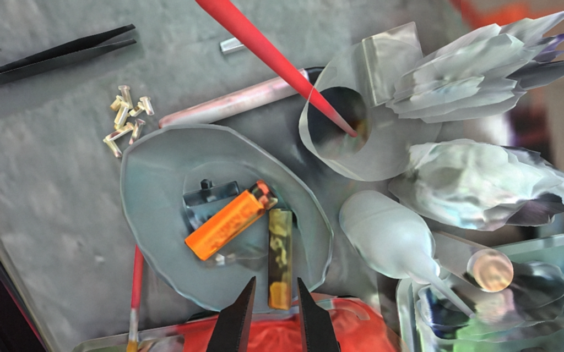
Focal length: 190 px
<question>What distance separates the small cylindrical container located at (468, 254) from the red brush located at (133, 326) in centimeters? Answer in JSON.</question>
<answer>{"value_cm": 26.4}</answer>
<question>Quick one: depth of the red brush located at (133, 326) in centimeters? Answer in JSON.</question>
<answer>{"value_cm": 16.2}</answer>
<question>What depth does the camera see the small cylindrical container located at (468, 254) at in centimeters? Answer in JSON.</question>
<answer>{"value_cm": 12.7}</answer>
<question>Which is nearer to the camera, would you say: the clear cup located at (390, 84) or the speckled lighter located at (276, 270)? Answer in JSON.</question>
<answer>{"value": "clear cup"}</answer>
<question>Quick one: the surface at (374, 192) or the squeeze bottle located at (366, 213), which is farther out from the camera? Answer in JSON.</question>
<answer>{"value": "surface at (374, 192)"}</answer>
